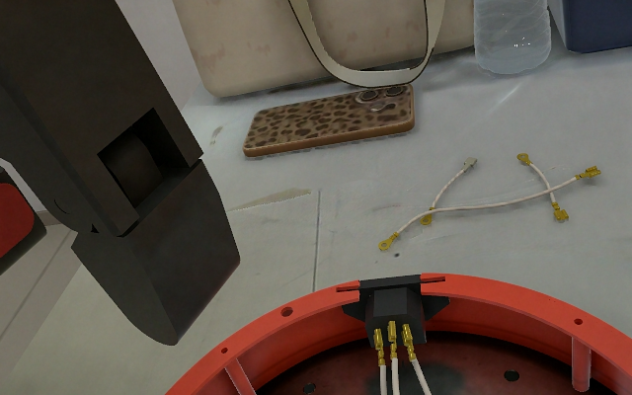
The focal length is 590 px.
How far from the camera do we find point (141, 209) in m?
0.176

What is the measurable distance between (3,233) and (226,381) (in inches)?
4.86

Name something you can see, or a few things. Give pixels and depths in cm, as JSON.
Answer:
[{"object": "leopard print phone", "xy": [358, 115], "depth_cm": 50.8}, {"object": "grey wire connector", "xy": [469, 163], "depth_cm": 42.4}]

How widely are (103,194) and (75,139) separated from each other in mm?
16

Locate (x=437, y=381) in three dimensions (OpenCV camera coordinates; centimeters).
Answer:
(5.4, 8.2, 26.1)

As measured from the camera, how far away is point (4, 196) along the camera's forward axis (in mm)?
269

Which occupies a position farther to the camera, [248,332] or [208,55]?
[208,55]

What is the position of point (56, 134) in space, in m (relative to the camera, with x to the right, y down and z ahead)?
(-0.065, -0.016, 0.149)

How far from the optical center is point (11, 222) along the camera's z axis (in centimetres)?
27.4

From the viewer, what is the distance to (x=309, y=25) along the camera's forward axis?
0.541 m

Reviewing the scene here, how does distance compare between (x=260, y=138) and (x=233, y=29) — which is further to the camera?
(x=233, y=29)

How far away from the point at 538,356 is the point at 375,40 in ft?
1.248

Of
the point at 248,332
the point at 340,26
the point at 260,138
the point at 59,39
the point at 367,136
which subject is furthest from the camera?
the point at 340,26

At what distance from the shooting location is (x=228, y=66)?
597 mm

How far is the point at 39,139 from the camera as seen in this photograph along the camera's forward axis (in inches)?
5.88

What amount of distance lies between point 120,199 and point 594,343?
16.7cm

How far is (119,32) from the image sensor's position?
0.534 ft

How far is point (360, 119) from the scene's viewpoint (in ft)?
1.643
